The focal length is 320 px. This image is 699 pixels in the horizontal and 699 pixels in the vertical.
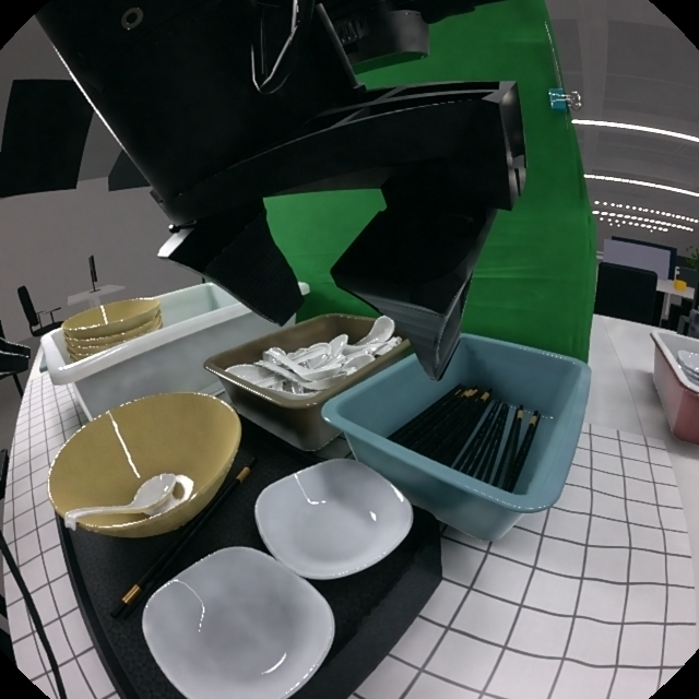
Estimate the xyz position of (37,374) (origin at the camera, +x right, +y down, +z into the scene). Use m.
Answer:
(-0.975, 0.077, 0.646)

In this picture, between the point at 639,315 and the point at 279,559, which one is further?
the point at 639,315

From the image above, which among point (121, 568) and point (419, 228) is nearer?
point (419, 228)

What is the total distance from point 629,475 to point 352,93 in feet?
1.429

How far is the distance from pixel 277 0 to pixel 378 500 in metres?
0.313

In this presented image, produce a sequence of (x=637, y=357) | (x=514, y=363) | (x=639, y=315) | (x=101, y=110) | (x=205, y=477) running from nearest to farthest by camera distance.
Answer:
1. (x=101, y=110)
2. (x=205, y=477)
3. (x=514, y=363)
4. (x=637, y=357)
5. (x=639, y=315)

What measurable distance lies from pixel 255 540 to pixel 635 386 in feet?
2.165

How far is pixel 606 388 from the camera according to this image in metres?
0.436

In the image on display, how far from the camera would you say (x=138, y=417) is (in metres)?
0.327

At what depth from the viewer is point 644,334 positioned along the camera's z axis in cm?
66.3

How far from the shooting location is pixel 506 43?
0.272 m

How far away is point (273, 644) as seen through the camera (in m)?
0.146

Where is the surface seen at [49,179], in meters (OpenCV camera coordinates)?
(-1.129, -0.639, 0.682)

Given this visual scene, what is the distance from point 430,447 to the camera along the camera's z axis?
33.3 cm

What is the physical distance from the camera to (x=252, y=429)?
0.400 m

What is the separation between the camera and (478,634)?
0.484ft

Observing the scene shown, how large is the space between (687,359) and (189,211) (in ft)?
2.387
